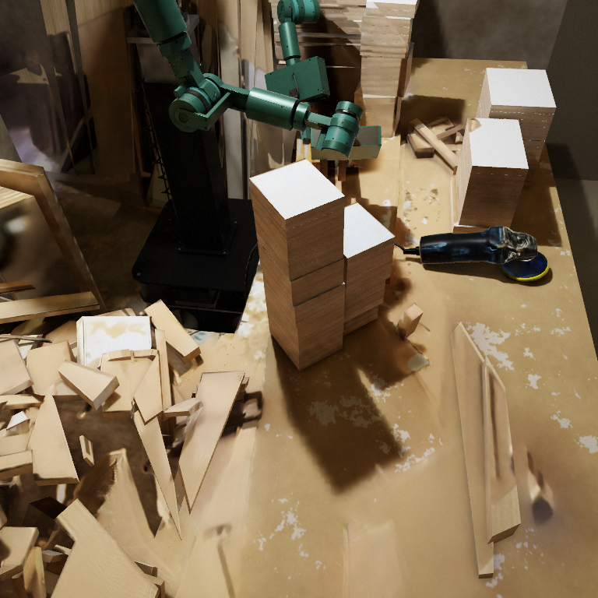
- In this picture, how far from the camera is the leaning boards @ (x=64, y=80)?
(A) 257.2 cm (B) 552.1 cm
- (A)
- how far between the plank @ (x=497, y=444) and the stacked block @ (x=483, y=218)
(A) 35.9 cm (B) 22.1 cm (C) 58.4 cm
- (C)
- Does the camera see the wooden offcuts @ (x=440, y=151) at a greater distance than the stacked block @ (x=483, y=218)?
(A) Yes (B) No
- (A)
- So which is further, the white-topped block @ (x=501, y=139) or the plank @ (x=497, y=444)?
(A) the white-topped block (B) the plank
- (A)
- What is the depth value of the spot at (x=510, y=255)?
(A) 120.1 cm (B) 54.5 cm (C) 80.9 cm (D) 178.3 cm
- (A)
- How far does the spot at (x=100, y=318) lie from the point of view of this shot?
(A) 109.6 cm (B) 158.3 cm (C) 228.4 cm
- (A)
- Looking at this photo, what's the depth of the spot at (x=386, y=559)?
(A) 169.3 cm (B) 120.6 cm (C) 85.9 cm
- (C)
